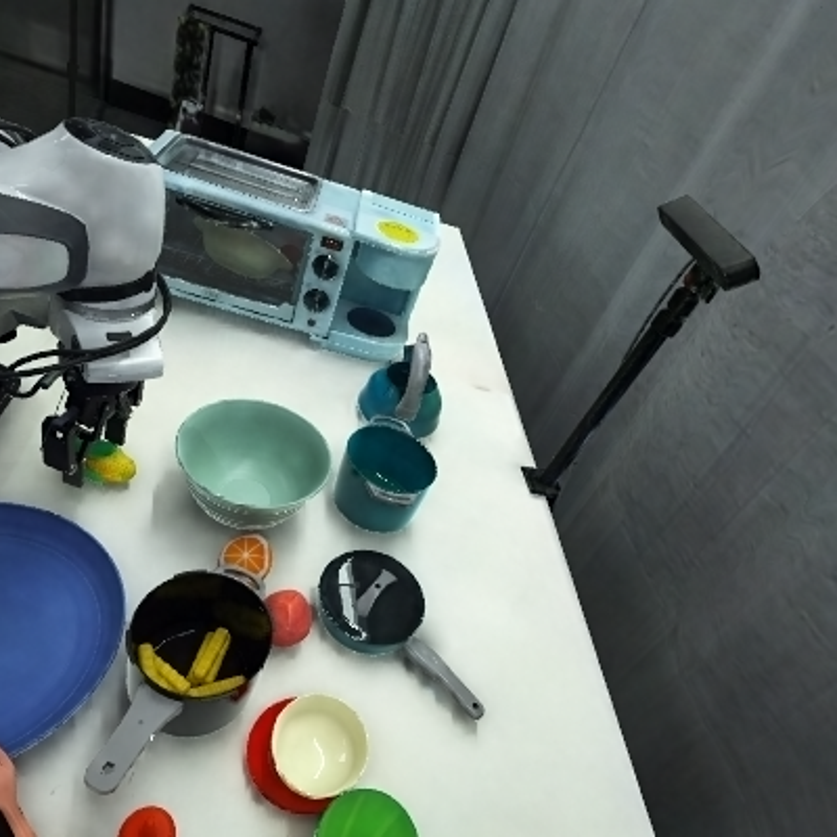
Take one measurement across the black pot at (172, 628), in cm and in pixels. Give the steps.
Physical size ≈ 10.2 cm
Opposite edges: (127, 668), (248, 702)
Apparent size = √((248 - 127)² + (702 - 668)²) = 126 px
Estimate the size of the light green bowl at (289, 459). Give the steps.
Physical size ≈ 15.9 cm
Opposite edges: (190, 490), (315, 428)
Apparent size = √((315 - 190)² + (490 - 428)²) = 140 px
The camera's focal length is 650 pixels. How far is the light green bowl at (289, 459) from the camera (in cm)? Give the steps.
Distance from the camera = focal length × physical size / apparent size = 650 × 15.9 / 140 = 73.8 cm
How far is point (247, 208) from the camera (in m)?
0.887
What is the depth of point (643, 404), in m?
1.126
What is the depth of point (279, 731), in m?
0.538
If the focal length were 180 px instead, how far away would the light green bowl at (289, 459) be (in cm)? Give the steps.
Distance from the camera = focal length × physical size / apparent size = 180 × 15.9 / 140 = 20.4 cm
